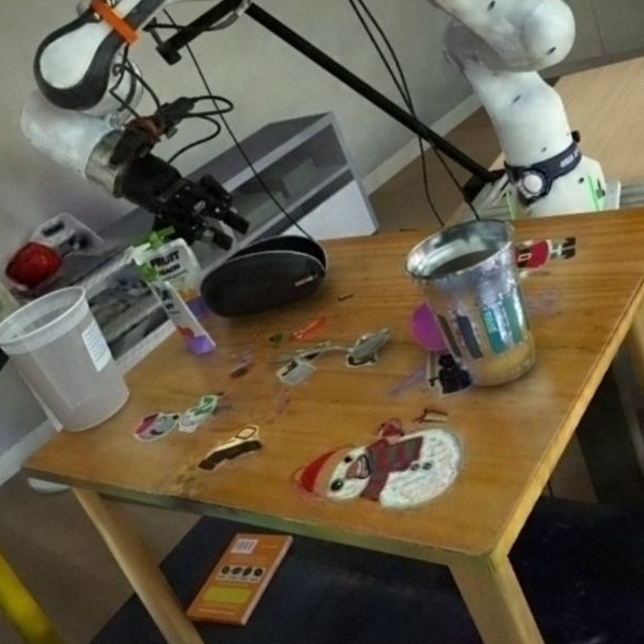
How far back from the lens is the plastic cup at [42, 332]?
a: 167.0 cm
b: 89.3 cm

b

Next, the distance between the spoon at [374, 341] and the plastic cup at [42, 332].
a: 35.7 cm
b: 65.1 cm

a

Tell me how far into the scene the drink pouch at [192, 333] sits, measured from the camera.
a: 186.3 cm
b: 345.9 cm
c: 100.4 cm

c

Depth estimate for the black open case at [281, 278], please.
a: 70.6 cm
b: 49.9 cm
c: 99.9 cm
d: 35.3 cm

c

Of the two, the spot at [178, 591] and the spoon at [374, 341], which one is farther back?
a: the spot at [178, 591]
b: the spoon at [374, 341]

a

